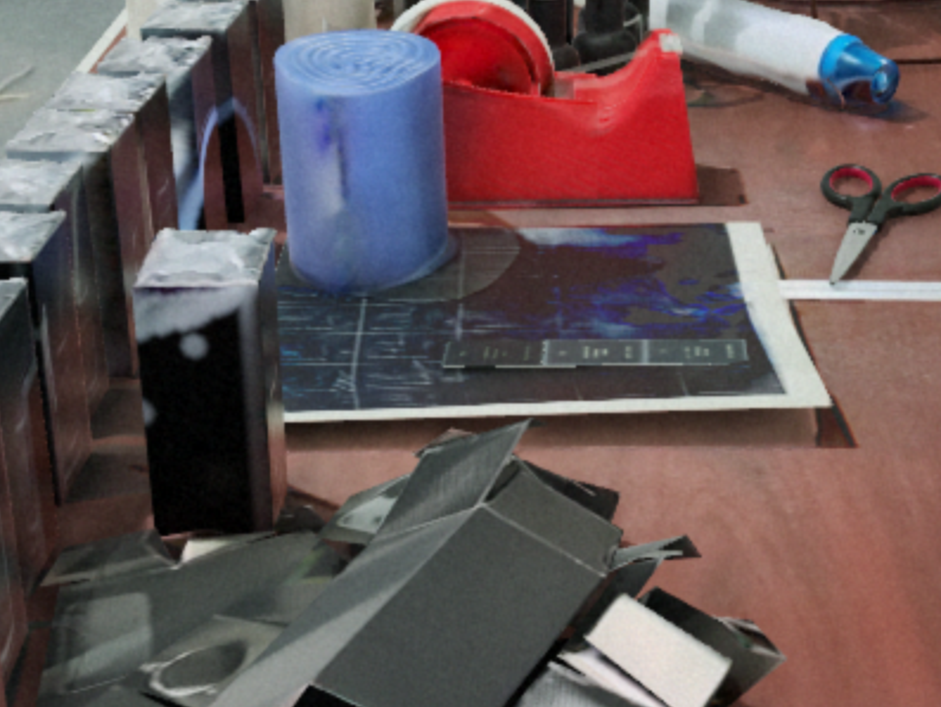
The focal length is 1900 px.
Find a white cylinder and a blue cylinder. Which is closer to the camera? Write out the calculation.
White cylinder: at (700, 24), depth ≈ 113.1 cm
Blue cylinder: at (366, 169), depth ≈ 84.7 cm
Depths: 84.7 < 113.1
Closer: blue cylinder
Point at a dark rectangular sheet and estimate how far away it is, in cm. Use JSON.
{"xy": [605, 274], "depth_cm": 87.9}
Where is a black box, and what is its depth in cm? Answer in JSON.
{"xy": [202, 321], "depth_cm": 64.3}
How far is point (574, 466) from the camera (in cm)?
72.6
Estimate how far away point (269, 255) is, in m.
0.663
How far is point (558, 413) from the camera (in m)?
0.764
